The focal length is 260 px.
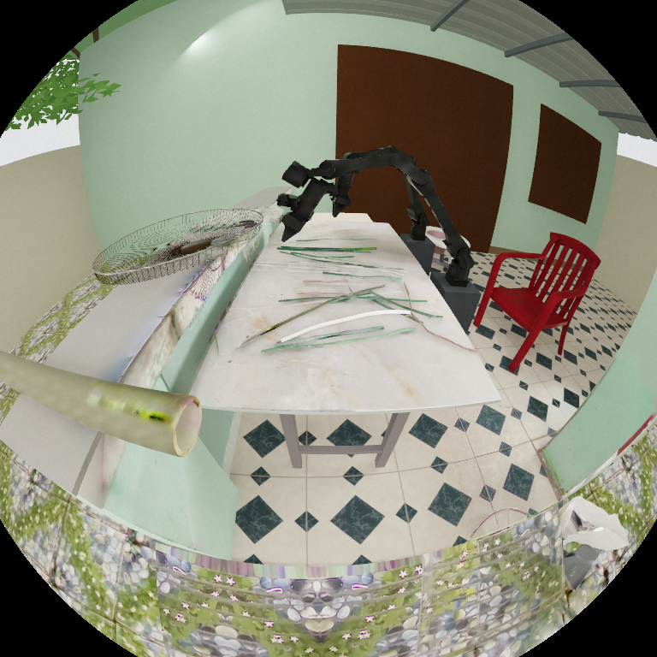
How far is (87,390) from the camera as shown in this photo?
0.181 metres

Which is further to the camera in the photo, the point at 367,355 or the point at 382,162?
the point at 382,162

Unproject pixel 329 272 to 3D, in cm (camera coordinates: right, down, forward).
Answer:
(0.4, -17.7, 81.5)

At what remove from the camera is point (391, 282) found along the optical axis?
782 millimetres

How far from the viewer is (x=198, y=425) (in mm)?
219

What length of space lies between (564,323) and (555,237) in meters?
0.535

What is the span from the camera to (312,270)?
83.7 cm

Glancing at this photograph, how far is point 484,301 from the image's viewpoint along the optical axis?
1.358 metres

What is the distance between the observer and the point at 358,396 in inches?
17.46

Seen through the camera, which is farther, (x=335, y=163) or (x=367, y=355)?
(x=335, y=163)

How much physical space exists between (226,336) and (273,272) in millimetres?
334

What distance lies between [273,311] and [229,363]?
0.636ft

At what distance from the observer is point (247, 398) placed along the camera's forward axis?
0.434m

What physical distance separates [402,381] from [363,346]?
119 mm

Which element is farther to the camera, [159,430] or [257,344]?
[257,344]

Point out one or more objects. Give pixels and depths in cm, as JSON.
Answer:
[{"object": "red armchair", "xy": [530, 316], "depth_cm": 110.4}, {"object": "long white strip", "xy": [405, 311], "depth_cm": 63.9}, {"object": "fan guard", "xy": [183, 246], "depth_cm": 69.4}]

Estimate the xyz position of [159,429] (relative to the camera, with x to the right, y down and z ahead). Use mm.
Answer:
(-136, 82, 169)

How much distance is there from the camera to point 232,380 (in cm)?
46.5
